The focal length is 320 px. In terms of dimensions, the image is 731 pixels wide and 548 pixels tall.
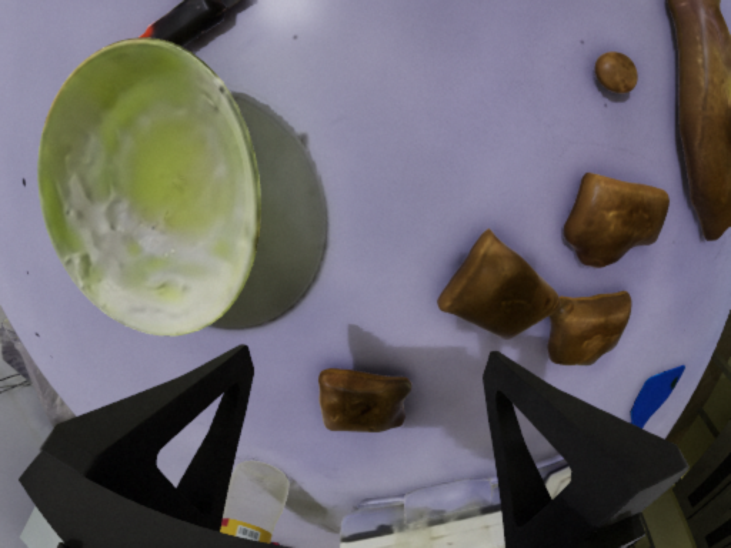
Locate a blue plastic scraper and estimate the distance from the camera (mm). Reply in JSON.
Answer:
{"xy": [638, 413], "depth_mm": 254}

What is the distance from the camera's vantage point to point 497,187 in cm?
16.5

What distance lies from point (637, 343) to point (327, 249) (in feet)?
0.931

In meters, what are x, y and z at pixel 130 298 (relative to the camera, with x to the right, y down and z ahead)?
(-0.149, 0.016, 0.164)

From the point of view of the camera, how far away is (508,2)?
115 mm

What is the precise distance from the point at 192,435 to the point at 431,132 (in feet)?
1.273

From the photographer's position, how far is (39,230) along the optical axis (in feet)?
0.627

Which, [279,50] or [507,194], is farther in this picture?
[507,194]

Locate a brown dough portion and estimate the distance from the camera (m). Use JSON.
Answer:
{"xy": [593, 223], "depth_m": 0.148}

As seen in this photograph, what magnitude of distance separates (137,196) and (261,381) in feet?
0.566

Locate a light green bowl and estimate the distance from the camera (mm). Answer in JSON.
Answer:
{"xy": [172, 200], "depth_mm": 171}

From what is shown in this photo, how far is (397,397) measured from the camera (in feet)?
0.705

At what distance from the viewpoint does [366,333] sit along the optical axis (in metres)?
0.215

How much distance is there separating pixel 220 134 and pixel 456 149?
0.412ft

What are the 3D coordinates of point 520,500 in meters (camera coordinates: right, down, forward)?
(0.048, 0.071, 0.074)

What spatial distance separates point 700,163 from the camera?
0.382ft

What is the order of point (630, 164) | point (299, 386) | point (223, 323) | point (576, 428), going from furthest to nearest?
point (299, 386) → point (223, 323) → point (630, 164) → point (576, 428)

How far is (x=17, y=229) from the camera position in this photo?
0.628ft

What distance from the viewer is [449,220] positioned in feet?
0.578

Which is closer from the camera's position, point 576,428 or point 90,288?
point 576,428
